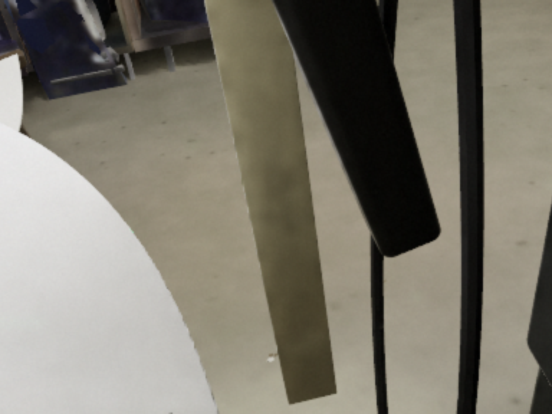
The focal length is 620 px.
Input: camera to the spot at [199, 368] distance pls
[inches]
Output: Maybe 8.5 inches.
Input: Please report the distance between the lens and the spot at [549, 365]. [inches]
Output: Roughly 5.7 inches from the viewpoint.
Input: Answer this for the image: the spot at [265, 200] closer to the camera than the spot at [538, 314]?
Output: No.
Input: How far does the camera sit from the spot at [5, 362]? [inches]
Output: 8.9 inches or so.
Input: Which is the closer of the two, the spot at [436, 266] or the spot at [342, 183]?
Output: The spot at [436, 266] is the nearer one.
